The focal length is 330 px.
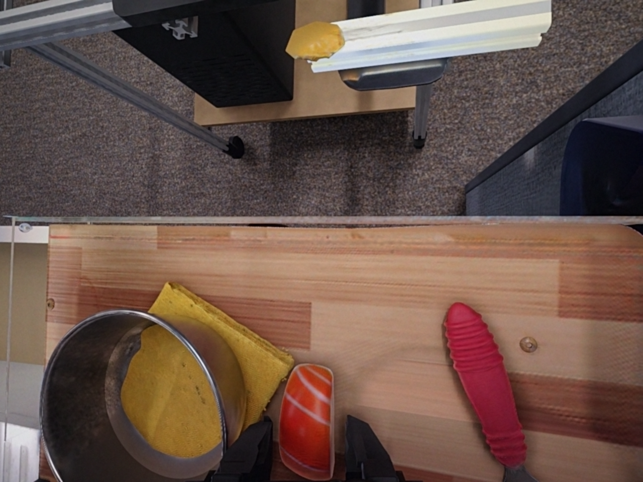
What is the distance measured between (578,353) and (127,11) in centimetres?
34.8

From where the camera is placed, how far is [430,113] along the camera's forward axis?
2.274ft

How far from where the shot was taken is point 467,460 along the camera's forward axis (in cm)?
17.8

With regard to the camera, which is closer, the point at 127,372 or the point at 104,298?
the point at 127,372

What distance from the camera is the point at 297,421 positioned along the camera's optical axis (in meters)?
0.17

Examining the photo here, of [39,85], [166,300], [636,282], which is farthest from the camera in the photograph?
[39,85]

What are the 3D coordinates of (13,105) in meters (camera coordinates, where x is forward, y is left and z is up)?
(1.017, 0.954, 0.420)

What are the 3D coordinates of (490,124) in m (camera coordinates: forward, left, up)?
(0.663, -0.341, 0.236)

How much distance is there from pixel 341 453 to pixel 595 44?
82.5 cm

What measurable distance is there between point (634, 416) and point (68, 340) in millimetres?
296

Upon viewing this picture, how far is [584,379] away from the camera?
0.540 ft

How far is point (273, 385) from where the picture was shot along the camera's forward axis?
0.20 m

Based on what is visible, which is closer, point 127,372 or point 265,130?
point 127,372

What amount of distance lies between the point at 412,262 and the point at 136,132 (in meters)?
0.95

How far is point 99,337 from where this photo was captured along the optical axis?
7.77 inches

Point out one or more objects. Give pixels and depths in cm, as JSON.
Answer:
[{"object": "spoon", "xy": [489, 375], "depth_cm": 16.3}, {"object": "silver metal bowl", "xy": [87, 433], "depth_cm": 20.1}]

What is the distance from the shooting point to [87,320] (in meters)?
0.18

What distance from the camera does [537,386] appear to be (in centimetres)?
17.0
